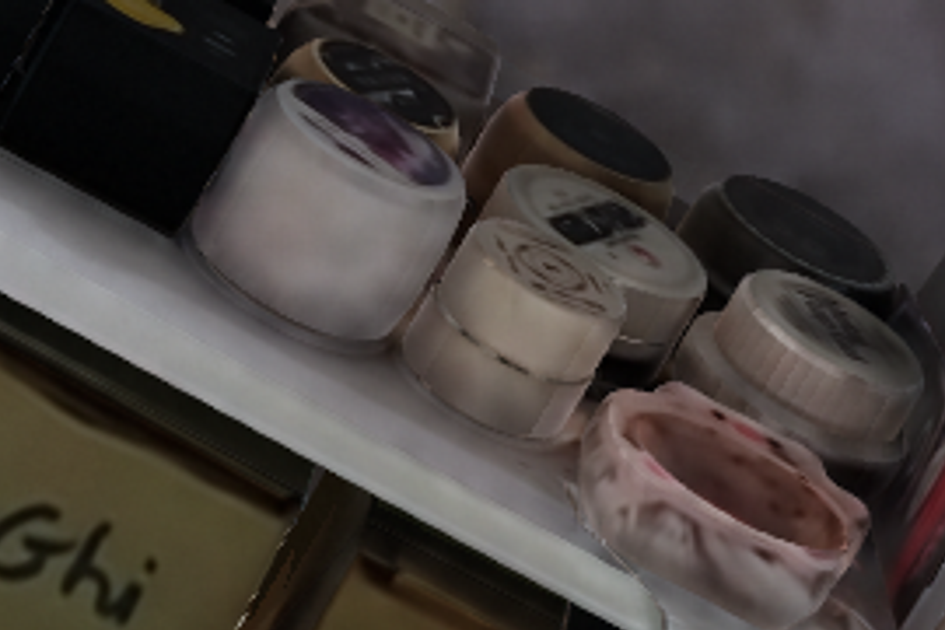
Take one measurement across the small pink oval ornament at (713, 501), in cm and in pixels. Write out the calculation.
Actual size ~ 4.4 cm
Opposite edges: (583, 434), (844, 570)
Size in pixels = sqrt((844 - 583)**2 + (570 - 434)**2) = 294 px
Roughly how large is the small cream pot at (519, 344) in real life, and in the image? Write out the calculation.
Actual size ~ 2.8 cm
Opposite edges: (437, 283), (594, 377)
Size in pixels = sqrt((594 - 437)**2 + (377 - 283)**2) = 183 px
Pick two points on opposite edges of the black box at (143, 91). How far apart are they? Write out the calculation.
Actual size ~ 3.2 cm
Opposite edges: (46, 39), (234, 140)
Size in pixels = sqrt((234 - 46)**2 + (140 - 39)**2) = 213 px
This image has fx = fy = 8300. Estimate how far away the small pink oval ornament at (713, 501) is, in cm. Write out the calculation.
Depth = focal length * actual size / size in pixels = 8300 * 4.4 / 294 = 124.2 cm
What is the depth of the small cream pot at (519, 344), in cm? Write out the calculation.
Depth = focal length * actual size / size in pixels = 8300 * 2.8 / 183 = 127.0 cm
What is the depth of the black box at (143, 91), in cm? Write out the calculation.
Depth = focal length * actual size / size in pixels = 8300 * 3.2 / 213 = 124.7 cm
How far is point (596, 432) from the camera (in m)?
1.245
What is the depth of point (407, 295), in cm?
125.1
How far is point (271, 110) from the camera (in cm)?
124.3
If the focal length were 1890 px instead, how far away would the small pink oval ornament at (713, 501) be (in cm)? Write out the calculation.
Depth = focal length * actual size / size in pixels = 1890 * 4.4 / 294 = 28.3 cm
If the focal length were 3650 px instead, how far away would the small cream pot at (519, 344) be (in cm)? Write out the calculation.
Depth = focal length * actual size / size in pixels = 3650 * 2.8 / 183 = 55.8 cm
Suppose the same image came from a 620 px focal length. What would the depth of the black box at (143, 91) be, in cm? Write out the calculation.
Depth = focal length * actual size / size in pixels = 620 * 3.2 / 213 = 9.3 cm
